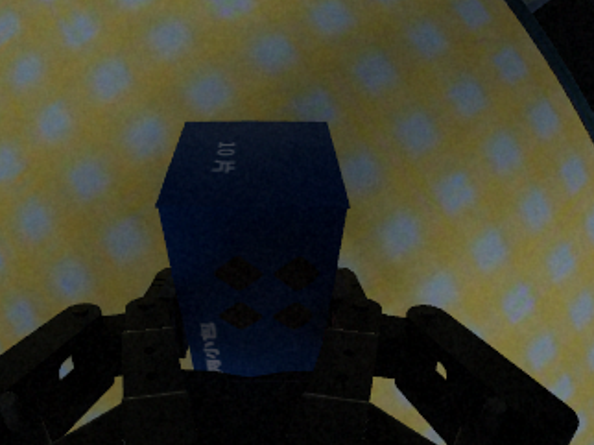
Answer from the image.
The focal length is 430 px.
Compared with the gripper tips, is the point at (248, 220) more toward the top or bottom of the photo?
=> top
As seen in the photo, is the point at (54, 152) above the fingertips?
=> yes
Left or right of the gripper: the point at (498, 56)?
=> right
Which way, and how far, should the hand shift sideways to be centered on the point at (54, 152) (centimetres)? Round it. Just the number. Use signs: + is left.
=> +16
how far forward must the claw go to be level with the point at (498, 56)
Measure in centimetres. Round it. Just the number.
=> 19
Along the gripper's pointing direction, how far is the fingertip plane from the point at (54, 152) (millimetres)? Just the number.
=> 161
